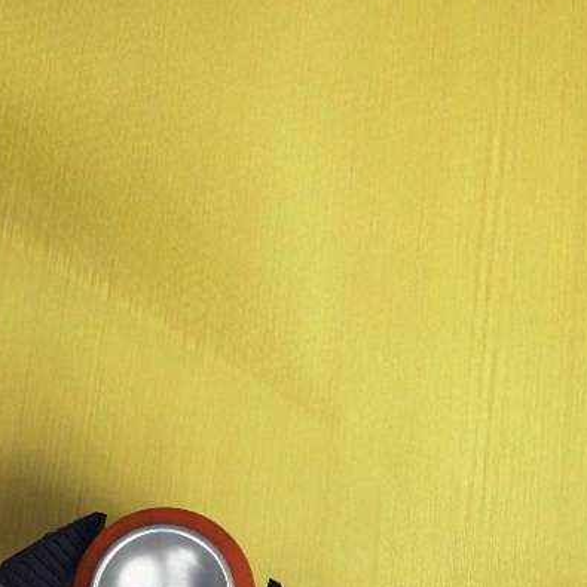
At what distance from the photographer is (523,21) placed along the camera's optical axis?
0.688 meters

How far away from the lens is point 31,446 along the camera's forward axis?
0.601m

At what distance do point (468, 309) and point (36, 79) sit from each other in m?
0.249

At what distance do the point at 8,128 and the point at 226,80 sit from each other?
114 mm

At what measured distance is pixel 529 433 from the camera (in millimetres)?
625

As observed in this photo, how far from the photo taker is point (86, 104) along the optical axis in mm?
653

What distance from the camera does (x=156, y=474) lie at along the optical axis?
1.977ft

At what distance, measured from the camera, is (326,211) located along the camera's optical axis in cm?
64.8

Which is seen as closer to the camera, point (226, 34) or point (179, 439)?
point (179, 439)

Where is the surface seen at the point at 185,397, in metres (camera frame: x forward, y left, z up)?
(0.614, 0.052, -0.050)

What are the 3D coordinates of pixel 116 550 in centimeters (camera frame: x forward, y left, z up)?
(44.4, 6.2, -9.1)

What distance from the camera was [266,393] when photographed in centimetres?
61.9

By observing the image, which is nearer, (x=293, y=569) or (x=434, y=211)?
(x=293, y=569)

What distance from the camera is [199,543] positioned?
0.447 metres

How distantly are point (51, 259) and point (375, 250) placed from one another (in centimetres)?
16.1

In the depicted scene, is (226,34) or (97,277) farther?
(226,34)

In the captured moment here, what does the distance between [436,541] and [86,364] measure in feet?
0.615
